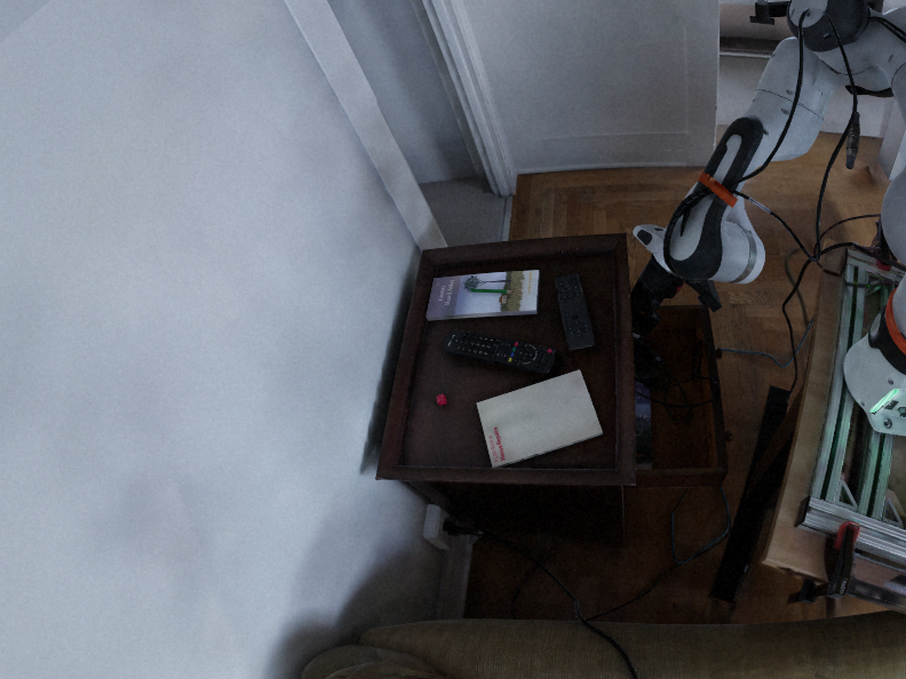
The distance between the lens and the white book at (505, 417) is 34.5 in.
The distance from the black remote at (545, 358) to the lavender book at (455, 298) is 9.4 in.
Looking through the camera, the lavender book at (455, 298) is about 39.8 in away.
